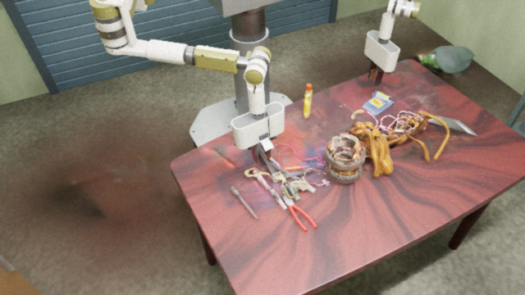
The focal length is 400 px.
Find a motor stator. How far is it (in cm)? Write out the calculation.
Location: (350, 163)
Edge pixels: (326, 159), (363, 145)
Size in pixels = √((363 - 326)² + (159 - 145)²) = 40 px
Actual size ≈ 12.9 cm
Distance = focal length × actual size / size in pixels = 400 × 12.9 / 40 = 129.0 cm
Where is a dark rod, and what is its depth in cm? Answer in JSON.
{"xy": [237, 194], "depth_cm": 130.5}
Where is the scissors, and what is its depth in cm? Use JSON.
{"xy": [276, 179], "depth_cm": 133.1}
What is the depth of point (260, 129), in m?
1.08
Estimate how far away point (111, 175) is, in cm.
232.4
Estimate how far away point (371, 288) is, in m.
1.83
